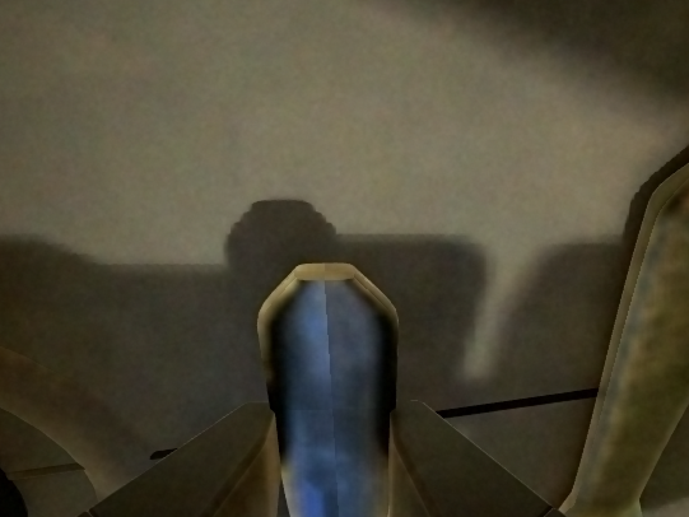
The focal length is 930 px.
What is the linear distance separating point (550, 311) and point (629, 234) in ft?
0.058

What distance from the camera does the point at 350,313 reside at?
0.315 feet

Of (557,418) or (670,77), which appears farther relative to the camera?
(557,418)

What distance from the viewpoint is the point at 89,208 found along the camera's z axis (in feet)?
0.386

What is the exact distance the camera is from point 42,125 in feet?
0.354

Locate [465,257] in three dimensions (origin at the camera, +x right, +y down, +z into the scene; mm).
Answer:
(16, 0, 124)

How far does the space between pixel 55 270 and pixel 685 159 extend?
83 millimetres

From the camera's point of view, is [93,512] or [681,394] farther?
[681,394]

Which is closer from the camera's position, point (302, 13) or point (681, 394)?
point (302, 13)

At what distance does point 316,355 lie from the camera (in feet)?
0.331

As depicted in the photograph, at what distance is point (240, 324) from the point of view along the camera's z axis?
0.442ft

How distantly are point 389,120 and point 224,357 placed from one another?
51 millimetres

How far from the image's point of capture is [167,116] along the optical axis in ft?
0.350

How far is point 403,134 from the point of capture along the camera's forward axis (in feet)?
0.355

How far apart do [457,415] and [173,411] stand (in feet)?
0.152

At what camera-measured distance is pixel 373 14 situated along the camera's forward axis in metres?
0.096

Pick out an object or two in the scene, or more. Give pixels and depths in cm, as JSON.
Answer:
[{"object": "fork", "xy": [306, 324], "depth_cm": 9.7}]

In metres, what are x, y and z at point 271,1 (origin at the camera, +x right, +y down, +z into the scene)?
(-0.007, -0.026, 0.095)
